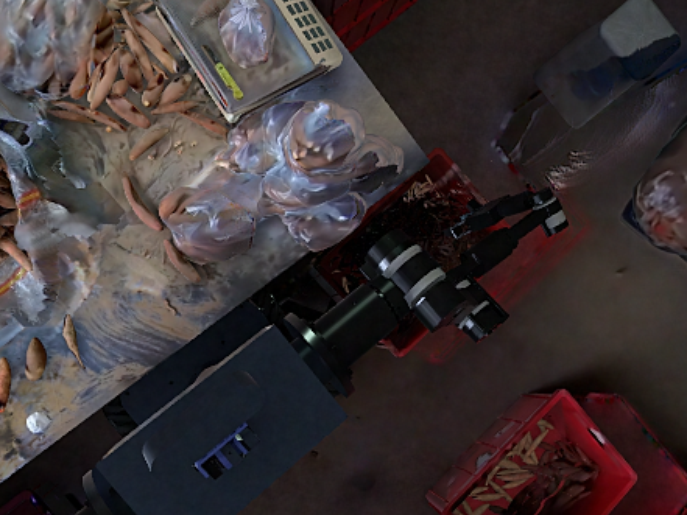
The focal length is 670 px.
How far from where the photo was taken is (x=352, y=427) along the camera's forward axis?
7.864 ft

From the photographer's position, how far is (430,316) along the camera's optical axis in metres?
1.099

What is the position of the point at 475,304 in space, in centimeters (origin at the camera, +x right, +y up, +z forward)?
(25.8, -9.1, 128.2)

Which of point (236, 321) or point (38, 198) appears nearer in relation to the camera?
point (38, 198)

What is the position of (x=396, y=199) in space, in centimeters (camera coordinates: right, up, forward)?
(20.5, 21.6, 253.1)

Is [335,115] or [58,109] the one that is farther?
[58,109]

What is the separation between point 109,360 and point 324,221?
572 millimetres

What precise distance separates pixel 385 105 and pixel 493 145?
102.1 cm

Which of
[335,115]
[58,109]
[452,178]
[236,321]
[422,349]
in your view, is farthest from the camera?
[422,349]

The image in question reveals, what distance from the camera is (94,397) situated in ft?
5.016

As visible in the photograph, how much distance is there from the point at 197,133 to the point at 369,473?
1.374 metres

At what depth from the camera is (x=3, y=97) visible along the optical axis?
157.8 centimetres

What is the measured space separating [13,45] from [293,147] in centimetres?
63.0

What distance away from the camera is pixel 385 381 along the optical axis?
2.439 metres

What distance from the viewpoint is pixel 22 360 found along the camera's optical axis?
4.967 ft

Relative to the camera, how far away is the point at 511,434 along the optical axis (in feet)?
7.471

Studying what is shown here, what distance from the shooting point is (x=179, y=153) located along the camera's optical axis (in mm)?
1624

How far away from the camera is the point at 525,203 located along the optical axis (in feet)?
5.213

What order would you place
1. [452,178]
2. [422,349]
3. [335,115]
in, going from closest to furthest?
1. [335,115]
2. [452,178]
3. [422,349]

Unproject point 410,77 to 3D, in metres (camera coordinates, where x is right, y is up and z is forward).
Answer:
(0.266, 0.699, 2.611)

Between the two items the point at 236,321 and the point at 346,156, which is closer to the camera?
the point at 346,156

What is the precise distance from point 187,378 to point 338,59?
3.397 feet

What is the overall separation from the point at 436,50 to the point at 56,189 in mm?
1652
